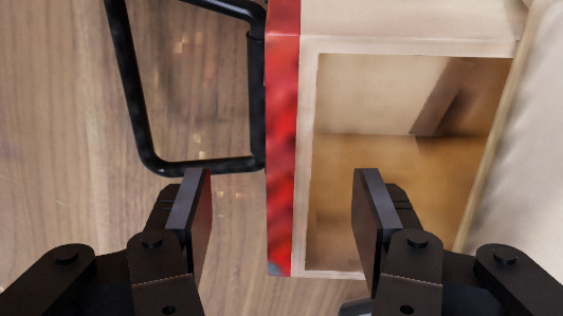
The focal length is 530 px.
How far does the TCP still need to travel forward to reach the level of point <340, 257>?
1.4 inches.
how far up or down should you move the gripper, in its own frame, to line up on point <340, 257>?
Down 1.9 inches.
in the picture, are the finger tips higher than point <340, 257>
Yes.
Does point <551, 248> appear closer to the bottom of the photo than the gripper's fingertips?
Yes.
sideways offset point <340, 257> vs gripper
Right 1.0 inches.
